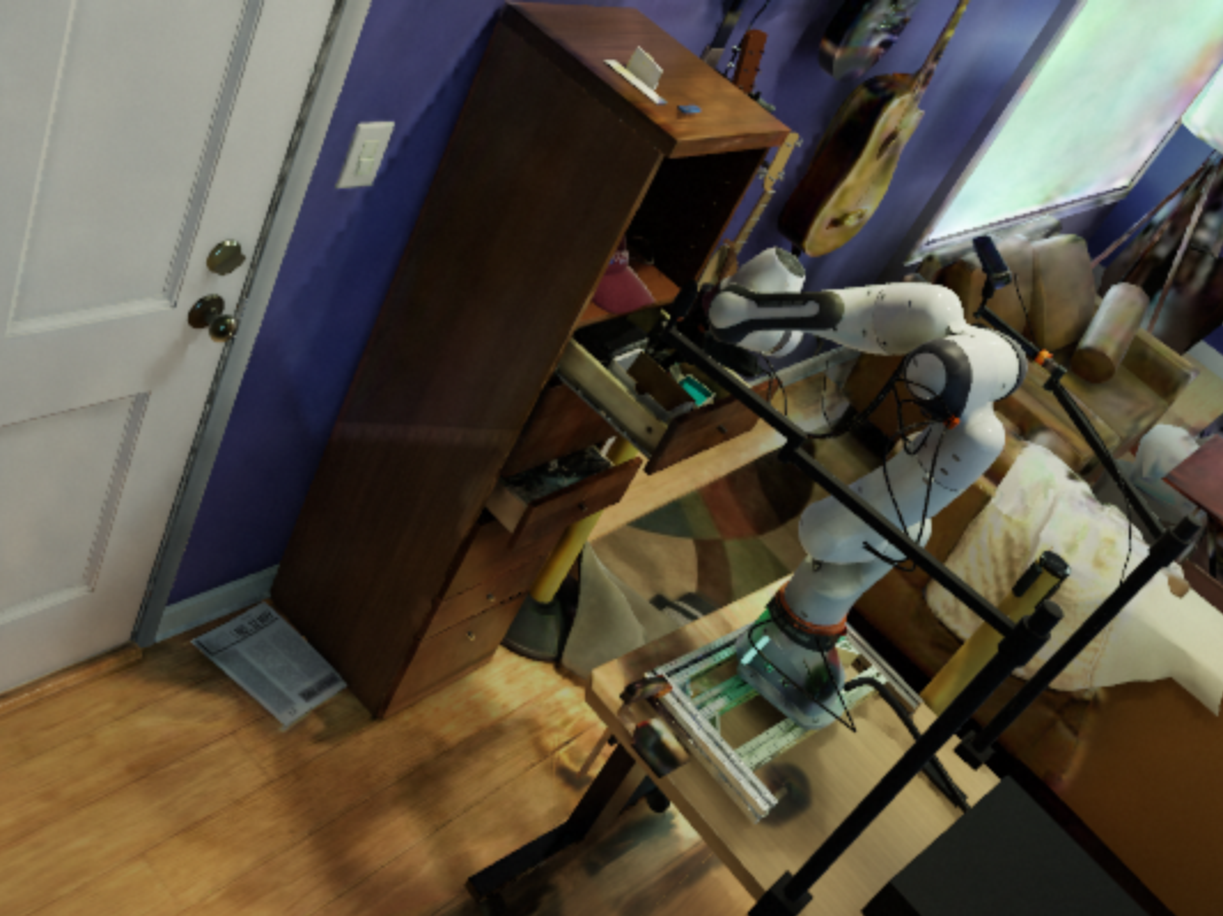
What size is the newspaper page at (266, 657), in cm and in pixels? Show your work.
Actual size: about 27.1 cm
Endpoints: (227, 622), (318, 704)
Size in the image = sqrt((318 - 227)^2 + (704 - 622)^2) = 122 px
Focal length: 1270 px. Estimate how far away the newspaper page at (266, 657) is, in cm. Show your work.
Depth = focal length * actual size / size in the image = 1270 * 27.1 / 122 = 282.1 cm
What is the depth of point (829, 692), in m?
2.163
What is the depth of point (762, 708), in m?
2.218
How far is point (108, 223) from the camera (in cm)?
183.1
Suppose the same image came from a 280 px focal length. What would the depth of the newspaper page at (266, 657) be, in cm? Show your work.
Depth = focal length * actual size / size in the image = 280 * 27.1 / 122 = 62.2 cm
